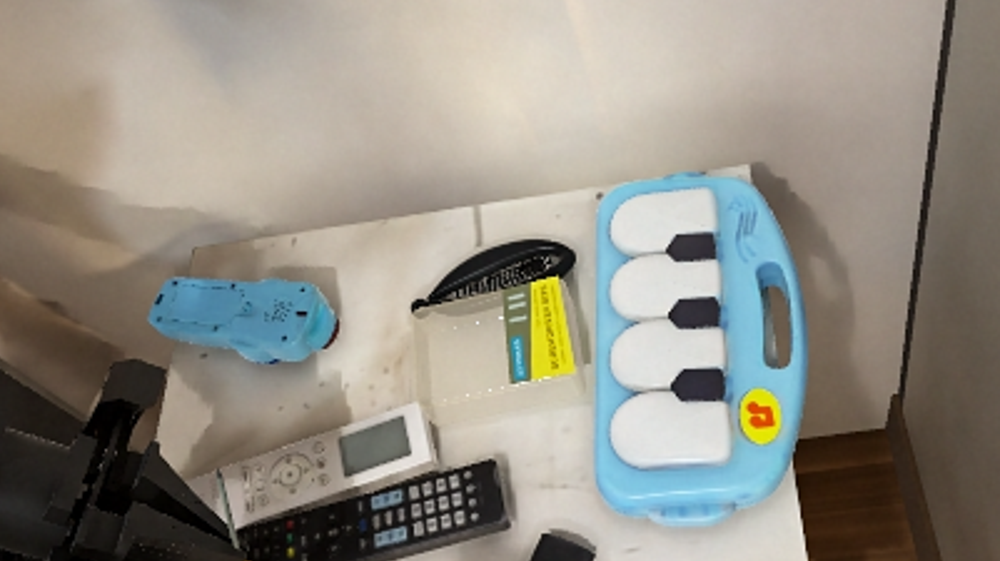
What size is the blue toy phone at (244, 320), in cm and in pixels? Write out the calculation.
True size ≈ 15.6 cm
Opposite edges: (150, 318), (338, 323)
Size in the image = √((338 − 150)² + (323 − 318)²) = 188 px
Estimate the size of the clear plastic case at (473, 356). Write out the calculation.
True size ≈ 12.5 cm
Opposite edges: (409, 370), (578, 334)
Size in the image = √((578 − 409)² + (370 − 334)²) = 173 px
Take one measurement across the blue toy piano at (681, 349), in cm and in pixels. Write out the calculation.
True size ≈ 14.5 cm
Opposite edges: (596, 349), (807, 349)
Size in the image = 807 − 596 = 211 px
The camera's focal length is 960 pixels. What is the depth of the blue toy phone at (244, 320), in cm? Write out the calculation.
Distance from the camera = focal length × true size / size in the image = 960 × 15.6 / 188 = 79.7 cm
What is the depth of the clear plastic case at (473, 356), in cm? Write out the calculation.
Distance from the camera = focal length × true size / size in the image = 960 × 12.5 / 173 = 69.4 cm
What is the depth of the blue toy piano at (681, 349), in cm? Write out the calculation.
Distance from the camera = focal length × true size / size in the image = 960 × 14.5 / 211 = 66.0 cm
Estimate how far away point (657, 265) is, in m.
0.688
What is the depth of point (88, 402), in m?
1.199
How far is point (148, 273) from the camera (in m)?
0.966
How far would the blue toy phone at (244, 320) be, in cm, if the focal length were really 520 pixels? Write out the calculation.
Distance from the camera = focal length × true size / size in the image = 520 × 15.6 / 188 = 43.1 cm
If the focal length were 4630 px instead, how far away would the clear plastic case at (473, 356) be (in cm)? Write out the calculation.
Distance from the camera = focal length × true size / size in the image = 4630 × 12.5 / 173 = 334.5 cm
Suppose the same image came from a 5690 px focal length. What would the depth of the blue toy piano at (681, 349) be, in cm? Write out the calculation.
Distance from the camera = focal length × true size / size in the image = 5690 × 14.5 / 211 = 391.0 cm
